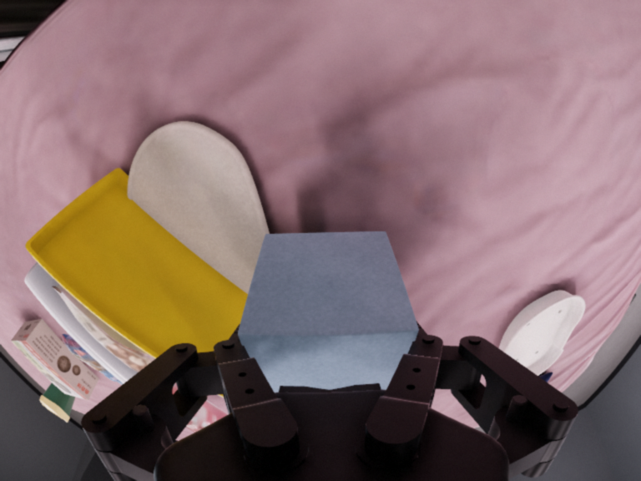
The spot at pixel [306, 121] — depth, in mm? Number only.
153

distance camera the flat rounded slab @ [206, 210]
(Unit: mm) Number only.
176

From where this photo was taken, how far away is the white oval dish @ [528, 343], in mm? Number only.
263

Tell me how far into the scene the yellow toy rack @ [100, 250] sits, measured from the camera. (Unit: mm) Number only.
138

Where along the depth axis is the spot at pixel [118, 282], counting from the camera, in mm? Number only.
140

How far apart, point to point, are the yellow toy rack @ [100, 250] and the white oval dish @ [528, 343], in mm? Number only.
423

